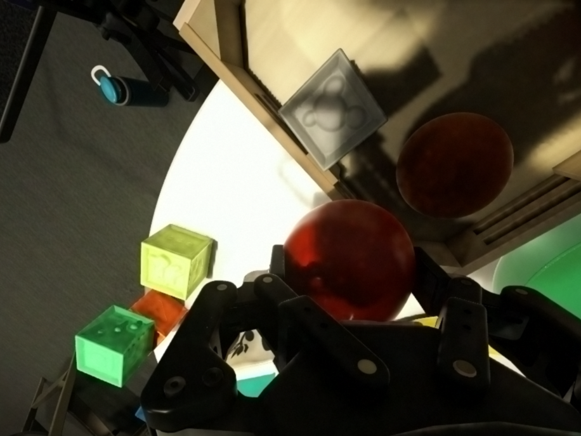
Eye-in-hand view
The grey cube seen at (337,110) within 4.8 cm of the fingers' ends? No.
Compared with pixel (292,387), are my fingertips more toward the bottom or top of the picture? Top.
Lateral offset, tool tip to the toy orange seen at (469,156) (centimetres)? Right by 7.7 cm.
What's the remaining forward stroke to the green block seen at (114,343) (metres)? 0.061 m.
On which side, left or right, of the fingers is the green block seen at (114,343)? Left.
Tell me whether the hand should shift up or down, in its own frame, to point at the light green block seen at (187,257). Down.
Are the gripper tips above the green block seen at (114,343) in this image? Yes.
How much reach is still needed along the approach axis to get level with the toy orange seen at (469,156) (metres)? 0.028 m.
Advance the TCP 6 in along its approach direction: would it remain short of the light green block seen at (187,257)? No.
